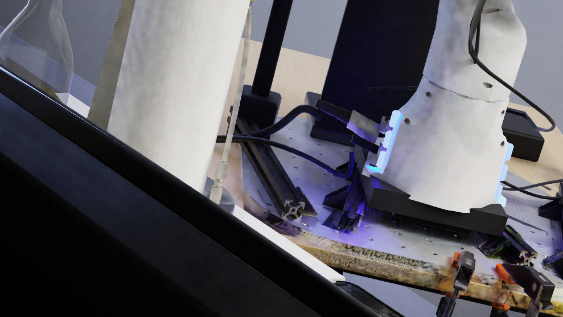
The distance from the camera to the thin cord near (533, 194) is 1.97m.
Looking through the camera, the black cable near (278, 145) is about 1.84m away.
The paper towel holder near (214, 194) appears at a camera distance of 1.38m.
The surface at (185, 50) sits 1.29m from the camera.
